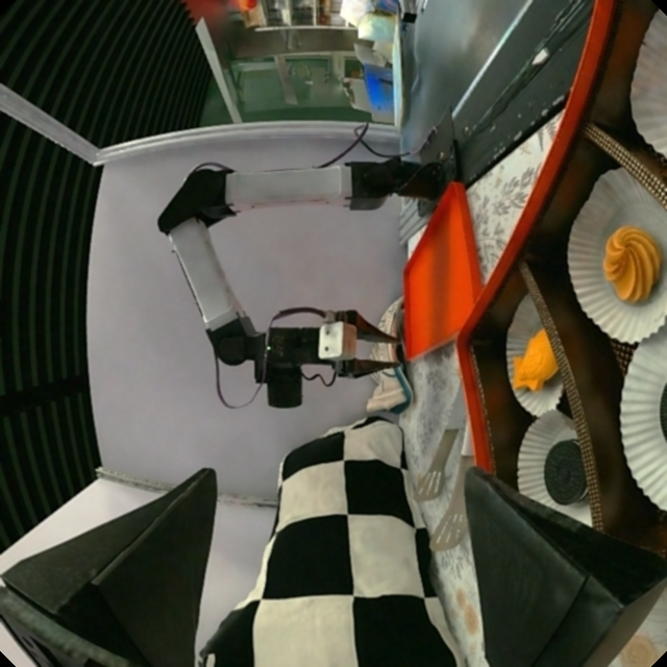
[request] In which lateral direction, left or right, does the swirl cookie at pixel [632, 250] sit relative to the gripper?
[reply] right
[request] Move the end effector until it points at the orange rimmed cookie box at pixel [562, 149] — how far in each direction, sideways and vertical? Report lengths in m. Just the number. Count left and up as positive.
[reply] [-0.124, 0.164]
[request] What's the approach-axis offset to the swirl cookie at pixel [632, 250] from the fingertips? Report lengths in m. Just the number.
[reply] 0.010
[request] Robot, how far forward along the gripper's axis is the orange rimmed cookie box at pixel [562, 149] from your fingertips? Report lengths in m. Just the number.
[reply] 0.024
[request] what sideways move puts the gripper in line with the point at [550, 430]? Report lengths in m. Just the number. Count left as positive.
[reply] -0.160
[request] Am I, at my fingertips, closer than 0.9 m to the orange red box lid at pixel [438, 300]? Reply YES or NO.
[reply] YES.
[request] Give the straight-line distance between the point at [590, 523] and the tool tip. Report lengths in m. Just the number.
[reply] 0.168
